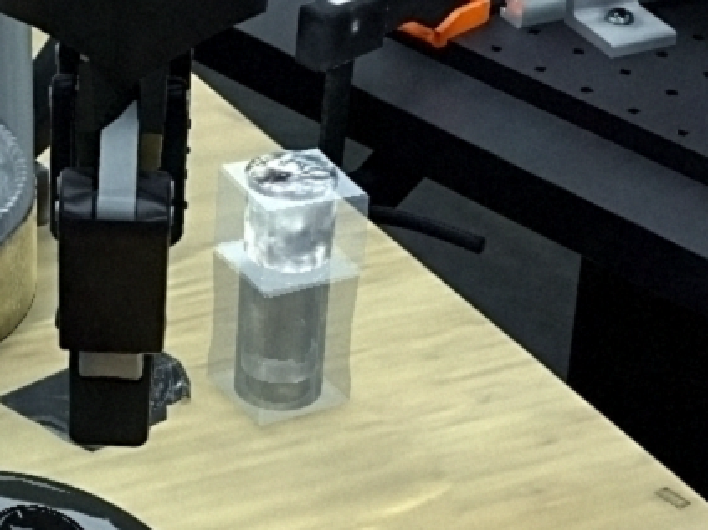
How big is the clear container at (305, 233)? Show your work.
True size ≈ 8.9 cm
Opposite edges: (279, 421), (295, 150)
Size in the image = sqrt((295 - 279)^2 + (421 - 150)^2) = 271 px
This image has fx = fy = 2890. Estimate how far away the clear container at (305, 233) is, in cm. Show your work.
Depth = focal length * true size / size in the image = 2890 * 8.9 / 271 = 94.9 cm
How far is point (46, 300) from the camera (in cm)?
101.0
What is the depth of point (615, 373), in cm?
127.7
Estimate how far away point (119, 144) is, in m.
0.713
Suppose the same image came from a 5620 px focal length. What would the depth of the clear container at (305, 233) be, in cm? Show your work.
Depth = focal length * true size / size in the image = 5620 * 8.9 / 271 = 184.6 cm
